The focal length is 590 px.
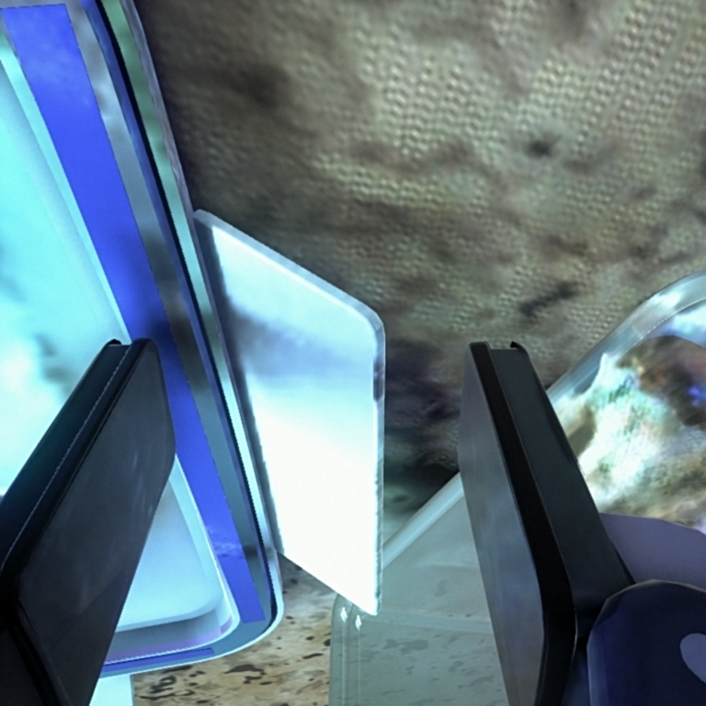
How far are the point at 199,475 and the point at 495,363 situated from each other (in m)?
0.06

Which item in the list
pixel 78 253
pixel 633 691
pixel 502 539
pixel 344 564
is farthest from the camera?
pixel 344 564

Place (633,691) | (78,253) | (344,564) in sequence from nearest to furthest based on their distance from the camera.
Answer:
(633,691) < (78,253) < (344,564)

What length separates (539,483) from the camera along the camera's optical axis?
5.3 centimetres

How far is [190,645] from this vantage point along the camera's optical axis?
15.3 cm

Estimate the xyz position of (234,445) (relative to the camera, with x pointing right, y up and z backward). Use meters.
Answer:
(-0.021, -0.017, -0.106)

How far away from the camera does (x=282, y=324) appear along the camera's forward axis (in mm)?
75

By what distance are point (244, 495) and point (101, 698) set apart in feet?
0.33

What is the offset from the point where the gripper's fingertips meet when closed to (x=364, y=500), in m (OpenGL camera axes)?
(0.006, -0.014, -0.010)

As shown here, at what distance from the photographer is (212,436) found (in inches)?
3.78

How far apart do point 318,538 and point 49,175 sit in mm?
76

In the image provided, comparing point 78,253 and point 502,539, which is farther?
point 78,253

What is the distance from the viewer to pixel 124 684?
0.17 metres

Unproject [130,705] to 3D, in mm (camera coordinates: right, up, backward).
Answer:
(-63, -100, -168)

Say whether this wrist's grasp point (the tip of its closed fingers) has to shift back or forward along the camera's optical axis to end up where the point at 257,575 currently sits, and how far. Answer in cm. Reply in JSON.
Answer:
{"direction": "forward", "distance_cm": 5.0}

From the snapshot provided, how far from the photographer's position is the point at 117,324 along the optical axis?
0.282ft

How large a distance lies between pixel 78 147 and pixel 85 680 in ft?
0.17

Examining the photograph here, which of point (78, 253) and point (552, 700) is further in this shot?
point (78, 253)

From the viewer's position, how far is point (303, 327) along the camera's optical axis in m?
0.07

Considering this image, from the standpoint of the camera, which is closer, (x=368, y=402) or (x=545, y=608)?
(x=545, y=608)

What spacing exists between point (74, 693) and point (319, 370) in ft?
0.14

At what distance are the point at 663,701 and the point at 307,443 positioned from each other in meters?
0.06

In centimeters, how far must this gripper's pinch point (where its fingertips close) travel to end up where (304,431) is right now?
1.0

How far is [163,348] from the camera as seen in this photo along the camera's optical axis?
0.267ft

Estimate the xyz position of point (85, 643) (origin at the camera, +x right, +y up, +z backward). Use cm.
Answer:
(-2.5, -2.7, -5.5)

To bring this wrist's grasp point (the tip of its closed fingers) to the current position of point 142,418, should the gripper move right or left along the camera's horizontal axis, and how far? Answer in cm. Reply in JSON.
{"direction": "left", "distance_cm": 2.1}

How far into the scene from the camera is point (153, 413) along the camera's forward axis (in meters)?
0.07
